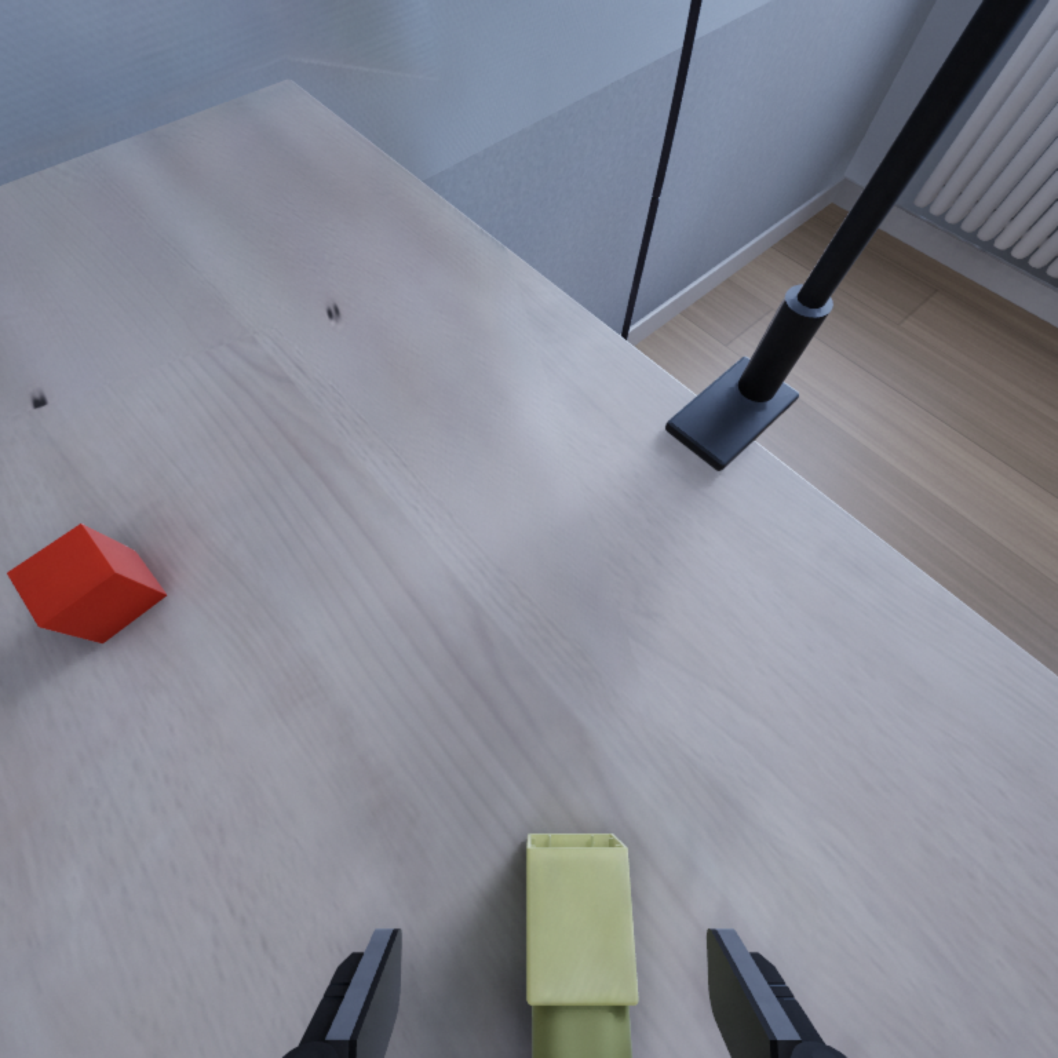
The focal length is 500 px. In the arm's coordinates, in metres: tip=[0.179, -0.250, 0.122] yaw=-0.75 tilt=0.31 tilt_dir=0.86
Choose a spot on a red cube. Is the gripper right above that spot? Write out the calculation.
Red cube: pixel (73, 579)
Spot straight below the gripper: (550, 923)
Error right in the picture ≈ -0.181 m
Error up in the picture ≈ 0.112 m
Picture right, in the arm's axes = (cos(yaw), sin(yaw)) = (cos(-0.75), sin(-0.75)) = (0.732, -0.682)
Picture up, in the arm's axes = (-sin(yaw), cos(yaw)) = (0.682, 0.732)
Move = error right × picture right + error up × picture up = -0.181 × (0.732, -0.682) + 0.112 × (0.682, 0.732) = (-0.056, 0.205) m
Target = tip + move = (0.179, -0.250) + (-0.056, 0.205) = (0.123, -0.045) m
Length of the move = √((-0.056)² + 0.205²) = 0.213 m
Lined up (within 0.02 m)? 0.213 ≥ 0.02, so no
